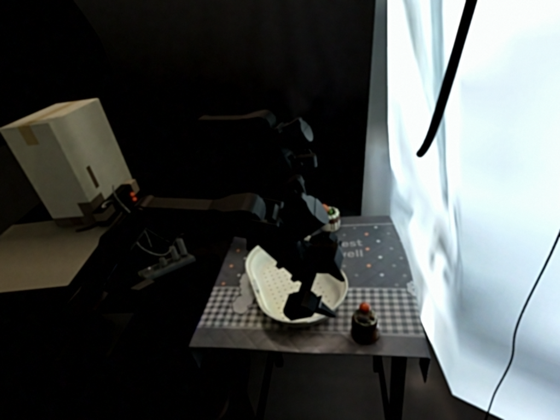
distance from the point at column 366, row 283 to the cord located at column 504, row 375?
Around 13.4 inches, point to point.
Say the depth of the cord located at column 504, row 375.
It's 22.2 inches away.
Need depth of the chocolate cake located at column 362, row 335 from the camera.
Depth: 27.4 inches.
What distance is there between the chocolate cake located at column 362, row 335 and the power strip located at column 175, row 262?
They're about 39.4 inches apart.
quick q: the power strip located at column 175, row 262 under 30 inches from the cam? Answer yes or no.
no
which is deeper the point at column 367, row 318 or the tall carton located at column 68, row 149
The tall carton located at column 68, row 149, by depth.
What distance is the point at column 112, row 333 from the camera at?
The camera is 32.8 inches from the point at column 112, row 333.
